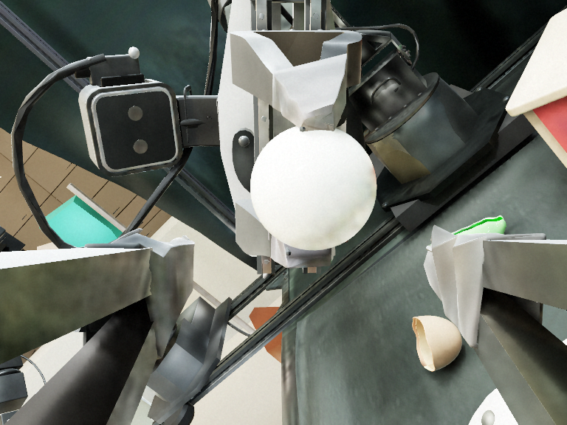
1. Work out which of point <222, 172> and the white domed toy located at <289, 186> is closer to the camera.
the white domed toy located at <289, 186>
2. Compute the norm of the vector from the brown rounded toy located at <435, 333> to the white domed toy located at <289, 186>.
around 30.7 centimeters
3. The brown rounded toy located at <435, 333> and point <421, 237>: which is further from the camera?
point <421, 237>
